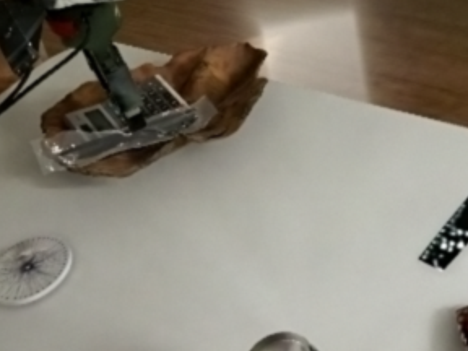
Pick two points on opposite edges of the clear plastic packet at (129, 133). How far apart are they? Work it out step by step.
Actual size ≈ 22.6 cm
Edges: (37, 158), (217, 111)
Apparent size = sqrt((217 - 37)^2 + (158 - 111)^2) = 186 px
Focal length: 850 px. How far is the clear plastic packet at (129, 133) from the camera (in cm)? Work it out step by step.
Distance = focal length * actual size / apparent size = 850 * 22.6 / 186 = 103.3 cm
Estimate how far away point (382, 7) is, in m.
2.65
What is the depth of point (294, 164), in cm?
101.8
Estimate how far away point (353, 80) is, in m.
2.40
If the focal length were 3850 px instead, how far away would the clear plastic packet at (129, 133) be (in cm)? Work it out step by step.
Distance = focal length * actual size / apparent size = 3850 * 22.6 / 186 = 467.8 cm
